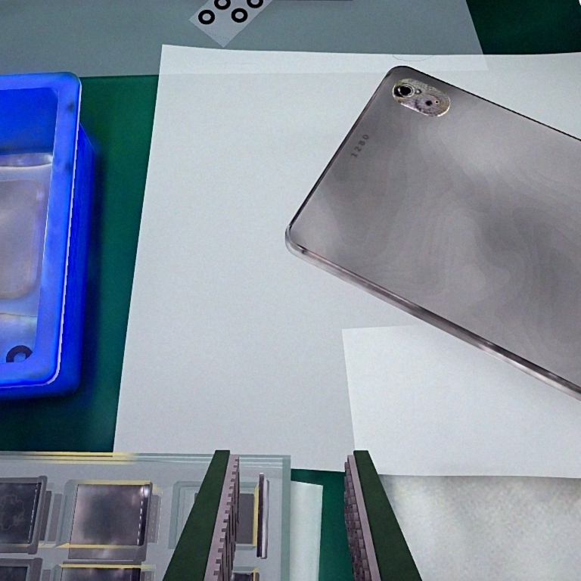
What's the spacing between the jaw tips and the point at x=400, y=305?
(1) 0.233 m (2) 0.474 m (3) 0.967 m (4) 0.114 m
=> (4)
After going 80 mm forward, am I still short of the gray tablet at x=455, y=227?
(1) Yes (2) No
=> (1)
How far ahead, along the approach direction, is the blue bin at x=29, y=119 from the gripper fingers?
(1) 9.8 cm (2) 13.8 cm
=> (2)
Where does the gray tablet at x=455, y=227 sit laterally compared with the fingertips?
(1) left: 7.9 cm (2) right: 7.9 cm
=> (2)
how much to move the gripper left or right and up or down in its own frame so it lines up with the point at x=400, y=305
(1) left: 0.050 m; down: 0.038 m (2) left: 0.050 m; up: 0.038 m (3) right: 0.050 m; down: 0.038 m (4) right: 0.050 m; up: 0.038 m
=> (4)
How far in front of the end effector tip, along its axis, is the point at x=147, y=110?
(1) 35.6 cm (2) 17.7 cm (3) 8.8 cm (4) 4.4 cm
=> (2)
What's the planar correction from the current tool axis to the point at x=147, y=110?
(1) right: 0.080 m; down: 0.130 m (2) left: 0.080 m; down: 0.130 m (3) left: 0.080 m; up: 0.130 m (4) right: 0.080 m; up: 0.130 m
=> (3)
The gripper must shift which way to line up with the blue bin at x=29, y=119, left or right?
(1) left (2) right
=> (1)
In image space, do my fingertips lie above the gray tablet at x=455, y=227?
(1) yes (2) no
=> (2)
